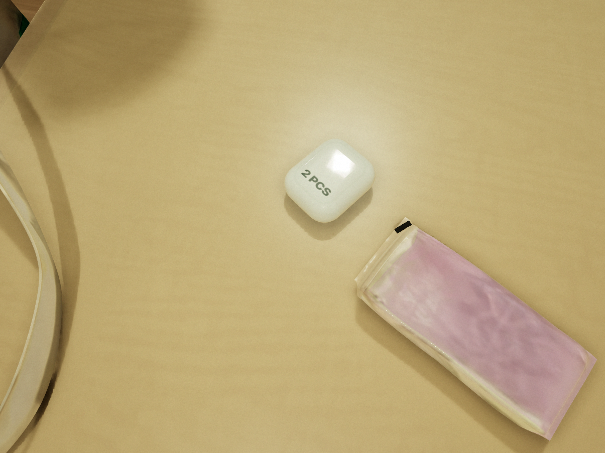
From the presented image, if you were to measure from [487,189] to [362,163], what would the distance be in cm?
8.7

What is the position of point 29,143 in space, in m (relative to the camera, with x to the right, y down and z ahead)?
(-0.198, -0.061, 0.275)

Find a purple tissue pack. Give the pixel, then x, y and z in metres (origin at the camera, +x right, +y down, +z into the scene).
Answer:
(446, 326), at (0.074, 0.052, 0.191)

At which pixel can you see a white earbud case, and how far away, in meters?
(328, 177), 0.229 meters

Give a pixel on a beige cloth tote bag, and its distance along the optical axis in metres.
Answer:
(9, 412), 0.182 metres

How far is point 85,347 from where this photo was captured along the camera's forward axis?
0.218 meters

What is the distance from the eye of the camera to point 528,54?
287mm

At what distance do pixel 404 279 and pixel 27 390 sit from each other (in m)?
0.202

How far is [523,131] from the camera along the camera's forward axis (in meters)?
0.260

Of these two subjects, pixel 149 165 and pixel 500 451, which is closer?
pixel 500 451

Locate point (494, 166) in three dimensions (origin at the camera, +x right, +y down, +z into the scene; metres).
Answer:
(0.130, -0.041, 0.251)

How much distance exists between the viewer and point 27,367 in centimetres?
19.1

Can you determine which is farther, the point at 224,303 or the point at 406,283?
the point at 224,303

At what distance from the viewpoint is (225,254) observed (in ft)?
0.772

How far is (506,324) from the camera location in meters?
0.190

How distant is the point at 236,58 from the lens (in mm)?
298

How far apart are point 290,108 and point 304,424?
8.21 inches

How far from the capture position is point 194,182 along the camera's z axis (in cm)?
25.6

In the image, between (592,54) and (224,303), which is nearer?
(224,303)

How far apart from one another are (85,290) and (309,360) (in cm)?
14.3
